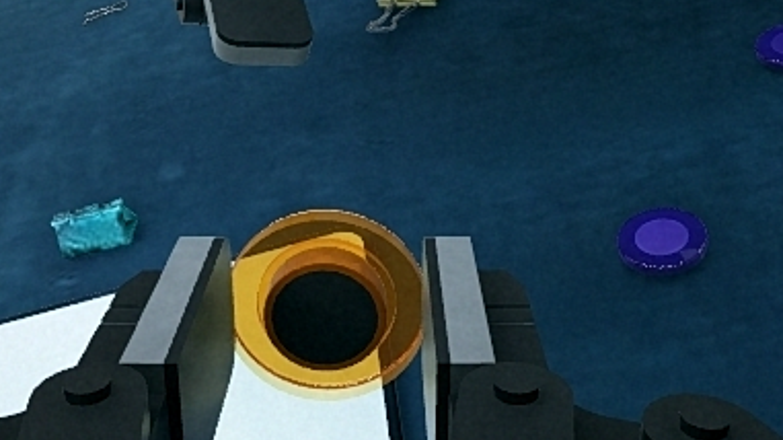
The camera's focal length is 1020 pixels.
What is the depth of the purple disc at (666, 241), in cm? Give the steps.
Real span: about 3.0 cm
Opposite edges: (617, 241), (706, 241)
Apparent span = 706 - 617 = 89 px
Distance = focal length * real span / apparent span = 1020 * 3.0 / 89 = 34.4 cm
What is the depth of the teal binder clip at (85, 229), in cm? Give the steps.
Real span: about 3.4 cm
Opposite edges: (57, 236), (137, 219)
Apparent span = sqrt((137 - 57)^2 + (236 - 219)^2) = 82 px
Distance = focal length * real span / apparent span = 1020 * 3.4 / 82 = 42.3 cm
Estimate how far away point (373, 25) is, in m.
0.517
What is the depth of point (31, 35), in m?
0.634
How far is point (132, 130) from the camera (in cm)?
51.2
